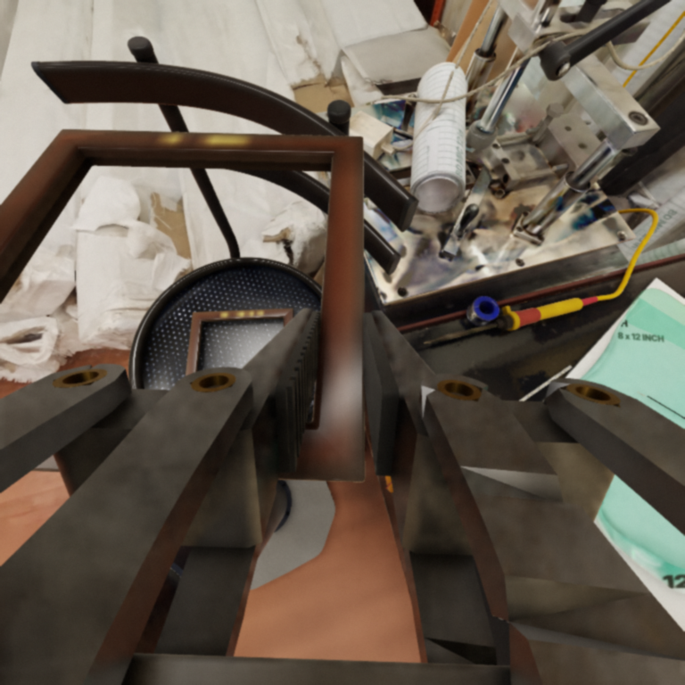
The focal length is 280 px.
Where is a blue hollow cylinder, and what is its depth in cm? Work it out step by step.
Pixel: (489, 303)
Endpoints: (471, 322), (493, 300)
Size in the image = √((493 - 471)² + (322 - 300)²) = 31 px
Actual size ≈ 3.4 cm
Distance = focal length × actual size / size in the image = 280 × 3.4 / 31 = 30.7 cm
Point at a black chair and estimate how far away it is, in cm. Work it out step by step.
Pixel: (146, 78)
Endpoints: (67, 60), (349, 134)
Size in the image = √((349 - 67)² + (134 - 60)²) = 292 px
Actual size ≈ 28.5 cm
Distance = focal length × actual size / size in the image = 280 × 28.5 / 292 = 27.3 cm
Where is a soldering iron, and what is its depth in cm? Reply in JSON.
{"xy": [588, 301], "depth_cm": 32.9}
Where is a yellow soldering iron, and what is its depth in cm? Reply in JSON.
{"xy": [515, 319], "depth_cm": 30.7}
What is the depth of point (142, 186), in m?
0.938
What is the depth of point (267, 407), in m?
0.046
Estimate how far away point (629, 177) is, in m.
0.719
